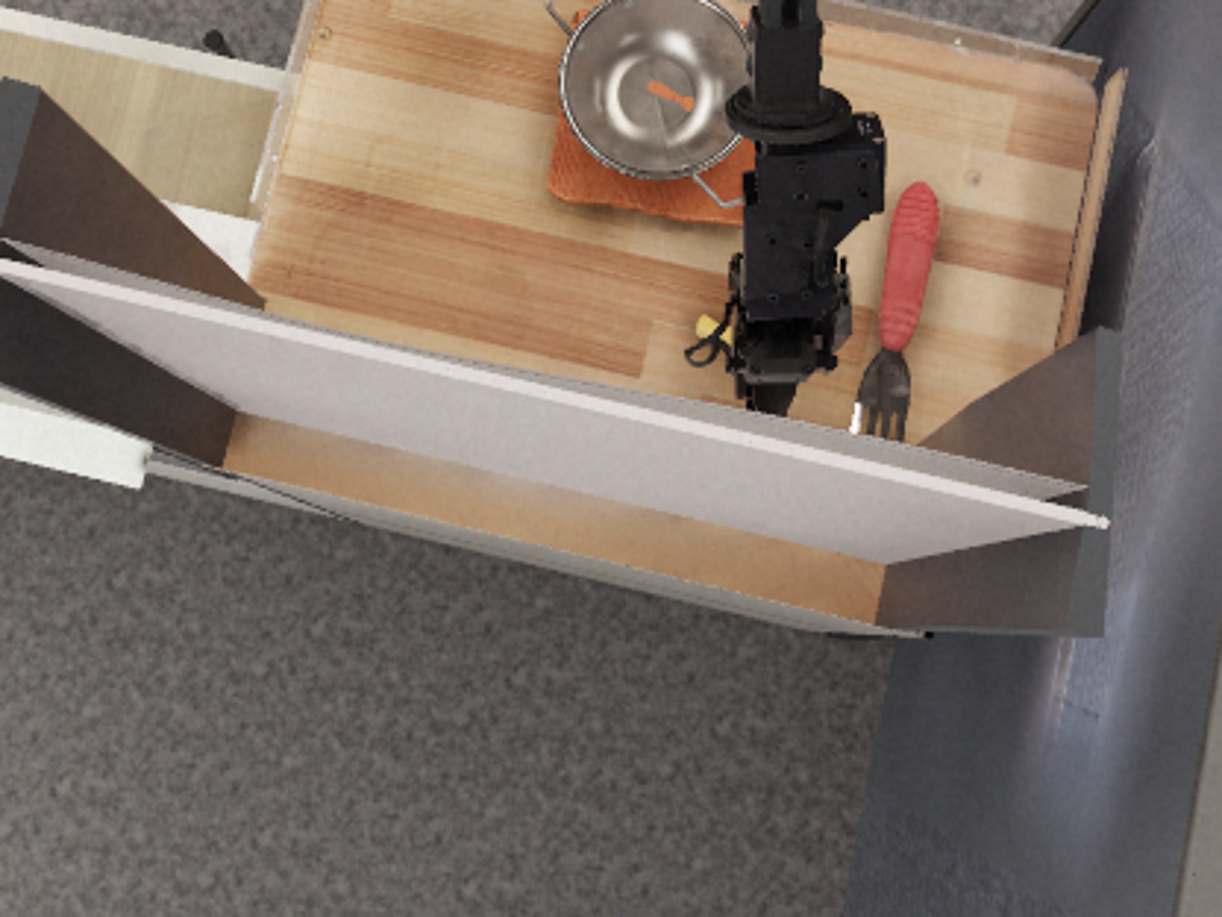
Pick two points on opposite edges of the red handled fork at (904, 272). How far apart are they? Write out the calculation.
Physical span ≈ 11.4 cm
Opposite edges: (881, 413), (920, 182)
Span in the image = √((920 − 881)² + (413 − 182)²) = 234 px
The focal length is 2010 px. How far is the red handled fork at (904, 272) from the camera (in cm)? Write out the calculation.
Distance = focal length × physical span / span in the image = 2010 × 11.4 / 234 = 97.9 cm
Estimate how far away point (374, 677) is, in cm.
154.6
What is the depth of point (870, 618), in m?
0.96
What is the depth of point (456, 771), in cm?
153.0
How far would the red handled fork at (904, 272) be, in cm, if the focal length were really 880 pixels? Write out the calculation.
Distance = focal length × physical span / span in the image = 880 × 11.4 / 234 = 42.9 cm
